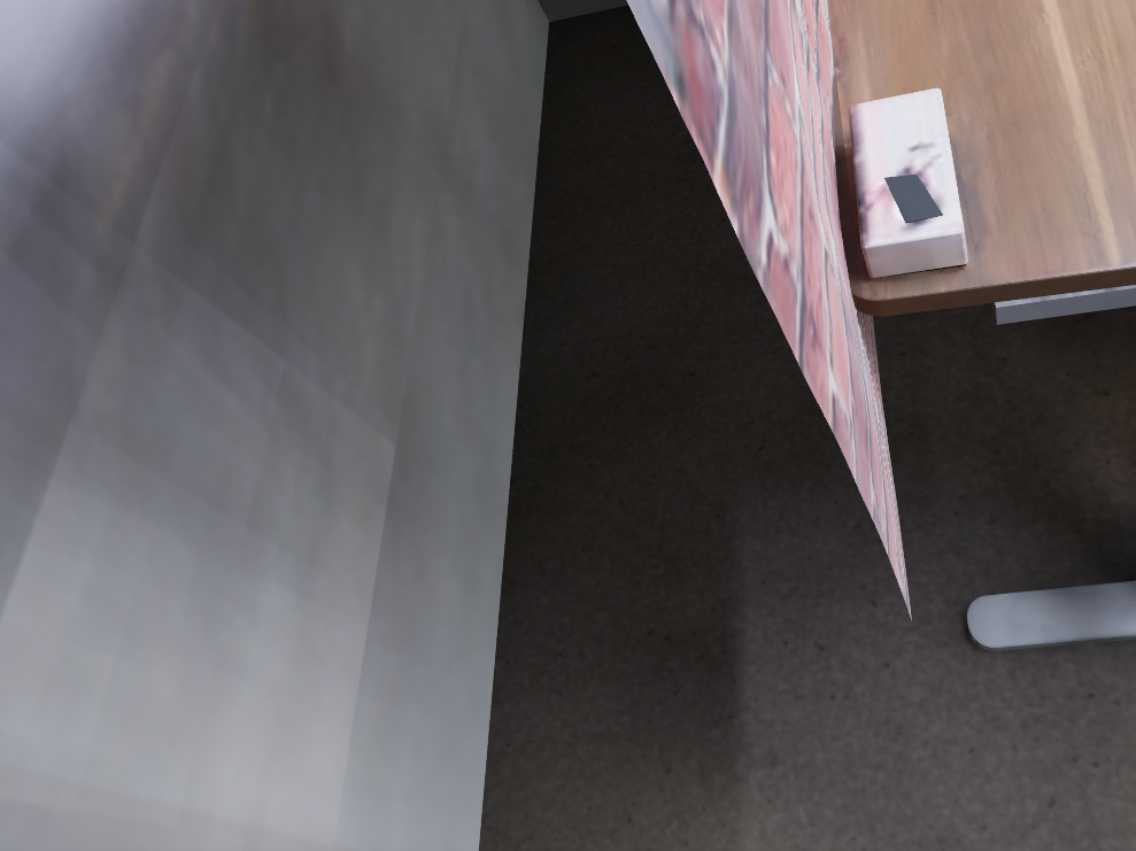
1. Is the breadth of the white small box at [916, 186] smaller than 5 in? (yes/no)
yes
2. What distance is the white small box at [916, 186] from the camera at (inches)? No need to be exact.
29 in
